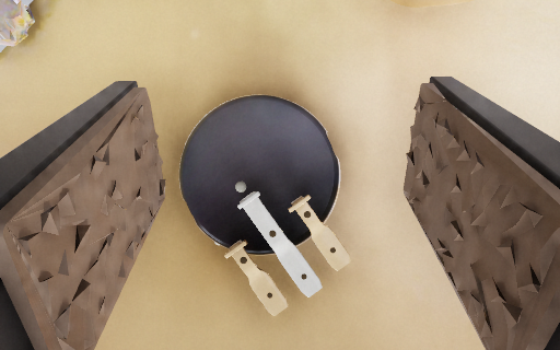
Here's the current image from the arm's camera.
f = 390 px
Question: Give the depth of the black round component @ (x=231, y=164) relative to the camera. Measure in millimeters. Reply in plain English.
Answer: Along the camera's viewing axis, the black round component @ (x=231, y=164) is 89 mm out.

Question: Is the spot at (x=413, y=205) more than 100 mm from where the picture was taken?
Answer: nope

Question: Please tell me the depth of the spot at (x=289, y=137) as seen from the camera. Measure in millimeters. Reply in plain English.
Answer: Looking through the camera, the spot at (x=289, y=137) is about 90 mm away.

Question: I'd like the distance from the camera to the spot at (x=282, y=246). Measure in millimeters. Reply in plain English.
Answer: The spot at (x=282, y=246) is at a depth of 85 mm.

Question: From this vantage point, how far off is the spot at (x=153, y=150)? Measure in millimeters. Reply in plain English.
Answer: The distance between the lens and the spot at (x=153, y=150) is 78 mm.

Question: Tell me how far into the scene the spot at (x=219, y=172) sits, measured from the camera. Measure in millimeters. Reply in plain English.
Answer: The range from the camera to the spot at (x=219, y=172) is 89 mm.

Question: How far back from the lens is the spot at (x=423, y=167)? Measure in millimeters. Reply in plain English.
Answer: The distance between the lens and the spot at (x=423, y=167) is 73 mm.

Question: Give me the depth of the spot at (x=422, y=223). Measure in millimeters. Reply in plain English.
Answer: Seen from the camera, the spot at (x=422, y=223) lies at a depth of 73 mm.

